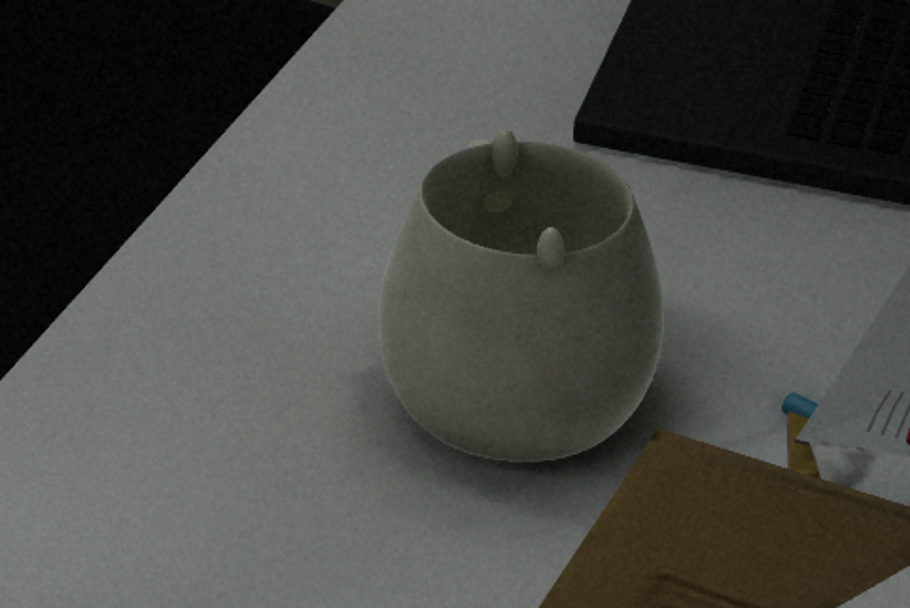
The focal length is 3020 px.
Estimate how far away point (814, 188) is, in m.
1.406
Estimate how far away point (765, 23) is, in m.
1.488
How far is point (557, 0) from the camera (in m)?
1.530
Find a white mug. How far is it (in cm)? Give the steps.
Pixel: (496, 330)
Endpoints: (479, 456), (571, 150)
Size in pixels = √((571 - 479)² + (456 - 150)²) = 320 px
True size ≈ 13.4 cm
Distance from the camera = focal length × true size / size in pixels = 3020 × 13.4 / 320 = 126.5 cm
